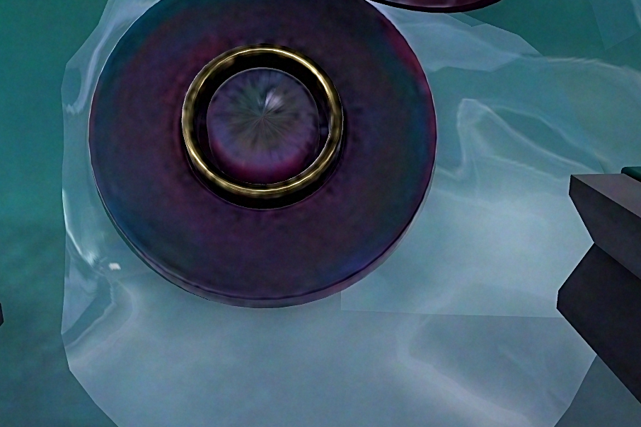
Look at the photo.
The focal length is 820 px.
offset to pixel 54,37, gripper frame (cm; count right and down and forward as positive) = -4.2, -2.6, 3.9
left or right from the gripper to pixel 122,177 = left
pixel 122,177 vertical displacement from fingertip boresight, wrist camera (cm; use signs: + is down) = -0.7
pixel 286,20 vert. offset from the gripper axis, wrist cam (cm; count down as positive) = -3.0
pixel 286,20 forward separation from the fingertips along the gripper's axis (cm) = 1.9
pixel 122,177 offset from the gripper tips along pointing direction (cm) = 0.6
